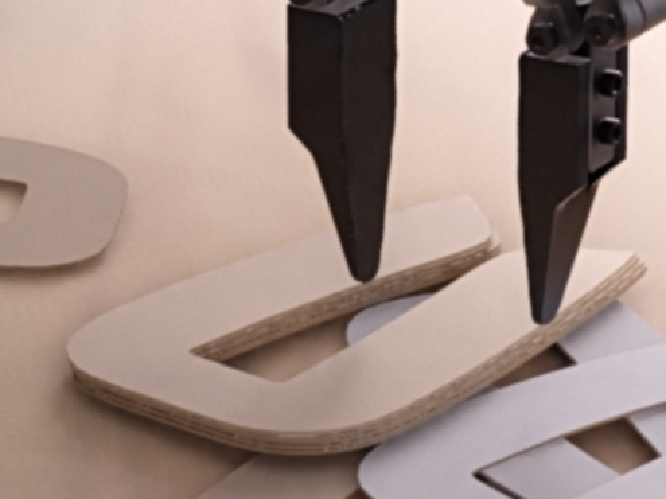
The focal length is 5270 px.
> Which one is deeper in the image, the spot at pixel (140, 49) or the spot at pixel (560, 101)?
spot at pixel (140, 49)
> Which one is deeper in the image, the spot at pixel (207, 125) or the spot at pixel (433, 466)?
spot at pixel (207, 125)
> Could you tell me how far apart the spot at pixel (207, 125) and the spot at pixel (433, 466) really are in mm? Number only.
178
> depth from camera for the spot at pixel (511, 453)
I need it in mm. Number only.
1021
